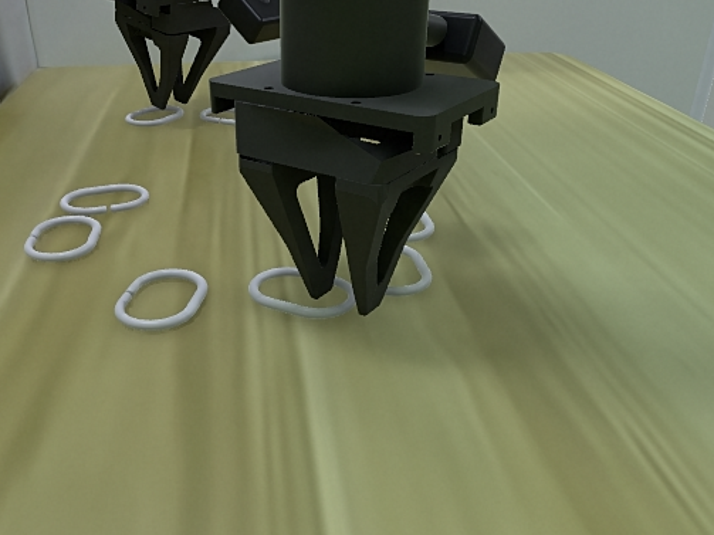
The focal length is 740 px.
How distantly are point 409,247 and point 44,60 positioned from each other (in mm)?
610

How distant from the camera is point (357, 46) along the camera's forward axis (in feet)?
0.874

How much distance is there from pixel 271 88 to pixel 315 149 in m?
0.031

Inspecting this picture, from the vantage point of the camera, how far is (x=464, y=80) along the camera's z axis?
0.304m

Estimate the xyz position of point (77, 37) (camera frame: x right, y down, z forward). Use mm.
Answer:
(-317, -262, 819)

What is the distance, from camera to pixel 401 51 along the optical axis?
0.896 ft

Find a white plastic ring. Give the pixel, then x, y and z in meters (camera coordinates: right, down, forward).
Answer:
[261, 278], at (-0.048, 0.006, 0.369)

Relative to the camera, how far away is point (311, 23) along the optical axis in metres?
0.267

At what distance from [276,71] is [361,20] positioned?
6.3 cm

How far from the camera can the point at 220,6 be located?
53.5cm

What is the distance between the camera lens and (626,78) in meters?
0.956

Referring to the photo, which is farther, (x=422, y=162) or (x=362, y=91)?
(x=422, y=162)

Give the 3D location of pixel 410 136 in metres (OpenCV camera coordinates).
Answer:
(0.022, -0.054, 0.311)

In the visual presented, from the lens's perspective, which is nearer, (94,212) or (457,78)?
(457,78)

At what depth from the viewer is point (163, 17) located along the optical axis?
0.549 metres

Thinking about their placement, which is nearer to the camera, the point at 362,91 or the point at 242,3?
the point at 362,91

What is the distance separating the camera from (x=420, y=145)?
0.258 meters

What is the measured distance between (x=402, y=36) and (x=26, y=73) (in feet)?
1.995
